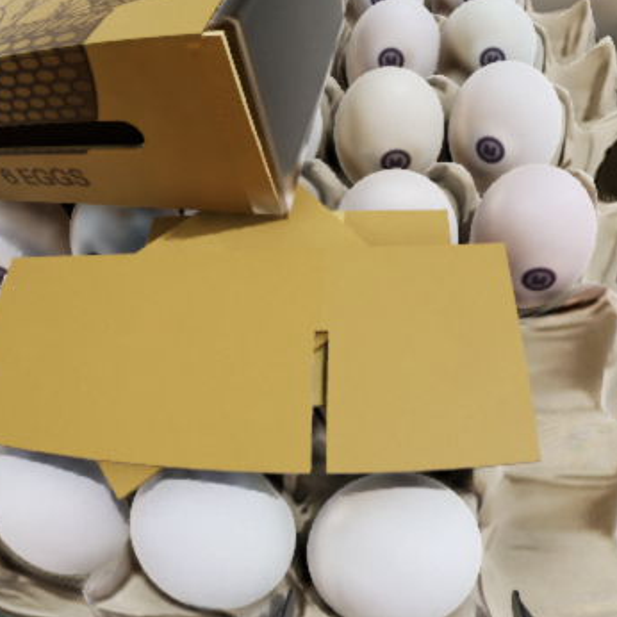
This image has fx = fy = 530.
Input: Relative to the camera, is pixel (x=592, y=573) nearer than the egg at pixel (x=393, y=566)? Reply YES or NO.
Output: NO
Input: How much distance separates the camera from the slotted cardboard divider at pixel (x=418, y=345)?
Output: ~11.7 cm
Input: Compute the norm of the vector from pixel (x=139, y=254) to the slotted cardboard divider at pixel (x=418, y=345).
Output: ~7.8 cm
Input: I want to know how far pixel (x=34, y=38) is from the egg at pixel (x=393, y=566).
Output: ~14.1 cm
